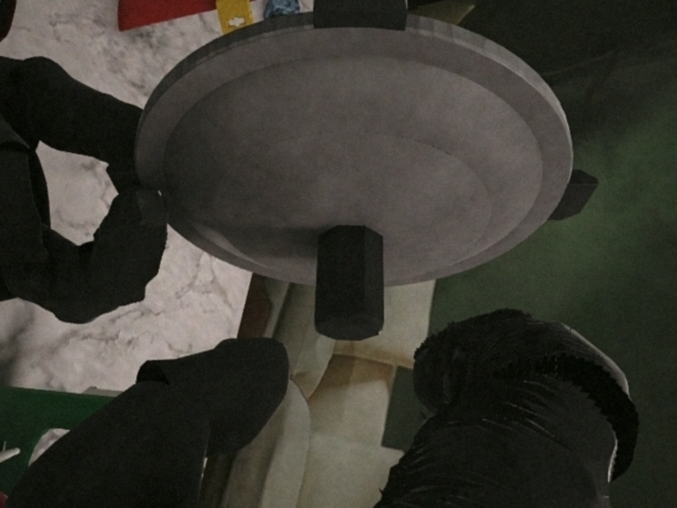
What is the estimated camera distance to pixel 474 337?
107 millimetres

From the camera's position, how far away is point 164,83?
0.481ft

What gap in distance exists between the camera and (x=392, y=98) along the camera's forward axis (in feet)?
0.459

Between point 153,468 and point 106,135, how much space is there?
0.127 meters

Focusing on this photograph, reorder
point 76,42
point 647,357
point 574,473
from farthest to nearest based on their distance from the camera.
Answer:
point 647,357, point 76,42, point 574,473

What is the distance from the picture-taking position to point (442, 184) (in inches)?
6.25

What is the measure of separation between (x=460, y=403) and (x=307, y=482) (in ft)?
2.757

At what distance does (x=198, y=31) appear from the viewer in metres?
0.686

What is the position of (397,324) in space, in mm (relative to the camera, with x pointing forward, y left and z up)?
(932, -93, -111)

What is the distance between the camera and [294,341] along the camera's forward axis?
0.982 m

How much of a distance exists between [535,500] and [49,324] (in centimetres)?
50.9

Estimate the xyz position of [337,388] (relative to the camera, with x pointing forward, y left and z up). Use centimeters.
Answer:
(91.2, 0.1, -20.9)

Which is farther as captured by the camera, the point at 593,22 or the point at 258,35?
the point at 593,22

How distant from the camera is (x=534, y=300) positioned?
0.872 meters

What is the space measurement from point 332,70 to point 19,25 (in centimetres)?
44.9

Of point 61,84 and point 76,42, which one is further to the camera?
point 76,42

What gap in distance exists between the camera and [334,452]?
866 millimetres

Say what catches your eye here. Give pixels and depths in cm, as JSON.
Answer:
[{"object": "grey disc", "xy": [267, 126], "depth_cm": 14.6}]
